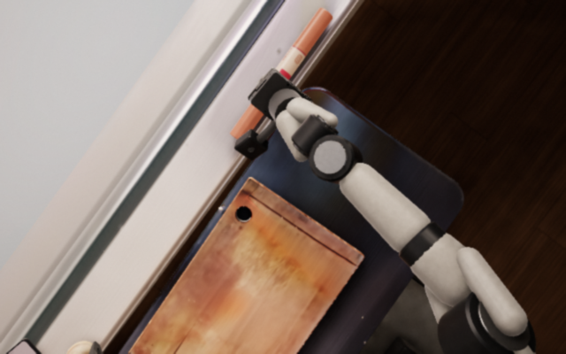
Query: Work out how far the wooden rolling pin located at x=309, y=32 is from the wooden cutting board located at x=267, y=299.
Result: about 49.5cm
Query: Between the point at x=241, y=212 and the point at x=322, y=73, what's closest to the camera?
Result: the point at x=241, y=212
Query: Is the point at x=460, y=9 in front of the wooden rolling pin located at x=309, y=32, as seen from the camera?
Result: no
Query: please estimate depth for the point at x=278, y=188
Result: about 88.4cm
Query: Length of the straight line joining the point at x=278, y=188 and the point at x=307, y=22?
Result: about 31.6cm
